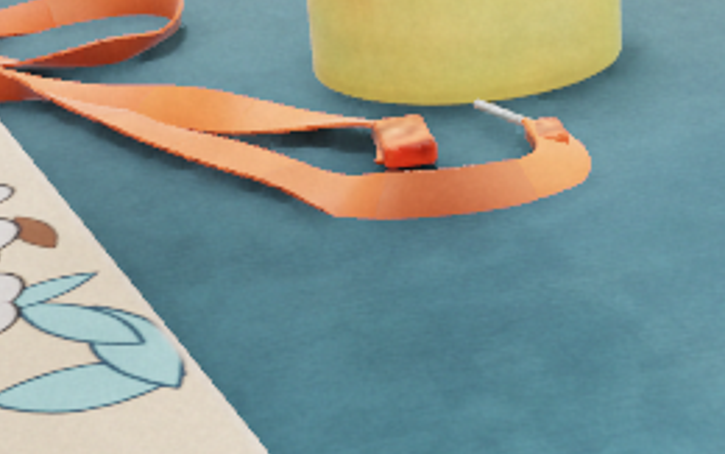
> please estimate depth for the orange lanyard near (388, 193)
around 426 millimeters
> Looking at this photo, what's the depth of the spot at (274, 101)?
around 515 millimeters
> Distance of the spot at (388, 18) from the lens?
around 492 millimeters
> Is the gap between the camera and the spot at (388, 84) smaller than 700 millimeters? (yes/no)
yes
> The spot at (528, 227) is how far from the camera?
around 414 millimeters
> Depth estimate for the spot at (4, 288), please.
around 398 millimeters
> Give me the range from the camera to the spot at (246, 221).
around 431 millimeters
